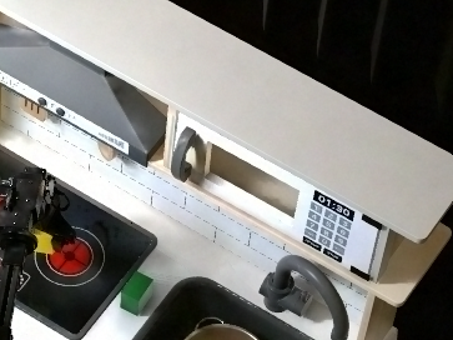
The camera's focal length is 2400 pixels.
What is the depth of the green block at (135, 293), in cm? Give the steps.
Physical span ≈ 5.2 cm
Edges: (125, 309), (147, 276)
Apparent span = √((147 - 125)² + (309 - 276)²) = 40 px
Depth = focal length · physical span / apparent span = 2400 · 5.2 / 40 = 312.0 cm
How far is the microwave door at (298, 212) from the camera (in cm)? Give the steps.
Physical span ≈ 26.1 cm
Edges: (174, 143), (374, 254)
Apparent span = √((374 - 174)² + (254 - 143)²) = 229 px
Depth = focal length · physical span / apparent span = 2400 · 26.1 / 229 = 273.5 cm
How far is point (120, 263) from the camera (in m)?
3.095
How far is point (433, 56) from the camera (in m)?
3.895
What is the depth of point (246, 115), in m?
2.738
